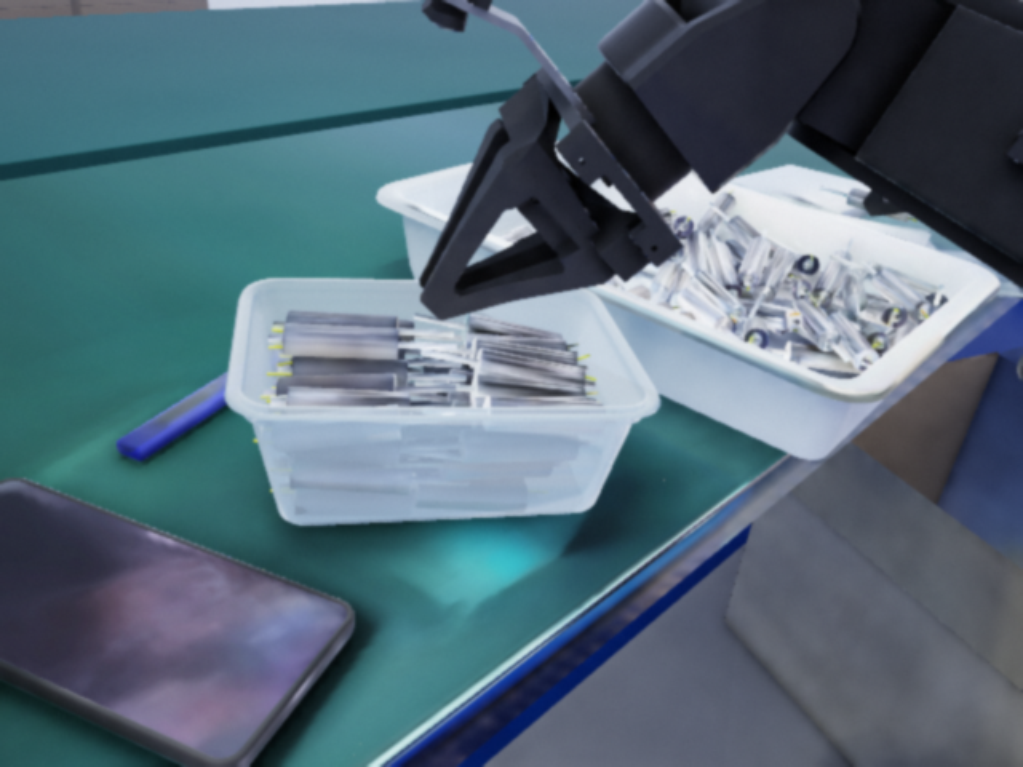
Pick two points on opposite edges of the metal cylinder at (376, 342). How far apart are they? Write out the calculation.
Actual span ≈ 8.3 cm
Edges: (268, 338), (456, 345)
Span in the image = √((456 - 268)² + (345 - 338)²) = 188 px
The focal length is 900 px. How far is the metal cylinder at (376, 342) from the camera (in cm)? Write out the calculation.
Depth = focal length · actual span / span in the image = 900 · 8.3 / 188 = 39.7 cm
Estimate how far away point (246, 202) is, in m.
0.734
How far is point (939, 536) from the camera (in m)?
1.029
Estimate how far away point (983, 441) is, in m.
1.444
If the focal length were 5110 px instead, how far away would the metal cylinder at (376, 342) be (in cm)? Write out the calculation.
Depth = focal length · actual span / span in the image = 5110 · 8.3 / 188 = 225.6 cm
